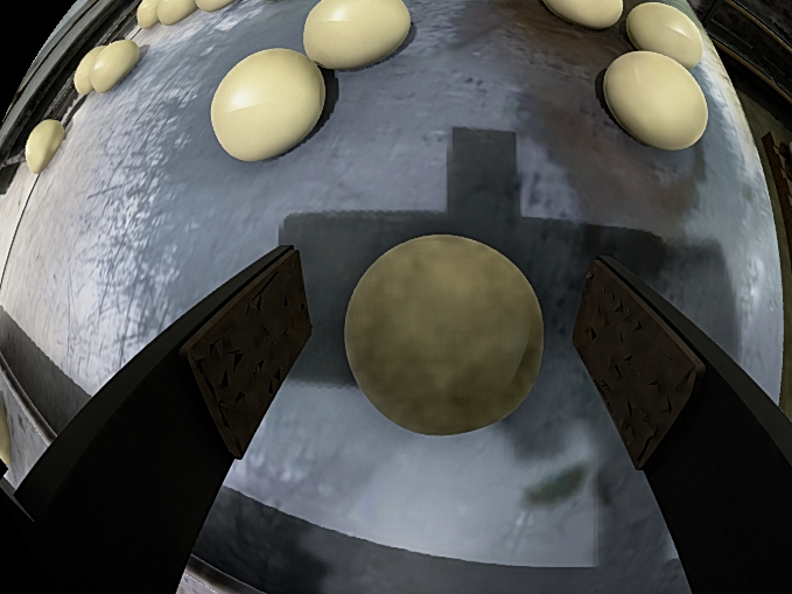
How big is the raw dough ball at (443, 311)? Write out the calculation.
True size ≈ 5.3 cm
Endpoints: (443, 234), (443, 436)
Size in the image = 436 - 234 = 202 px
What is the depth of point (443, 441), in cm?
10.7
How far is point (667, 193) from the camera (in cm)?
12.8
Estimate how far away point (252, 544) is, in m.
0.095
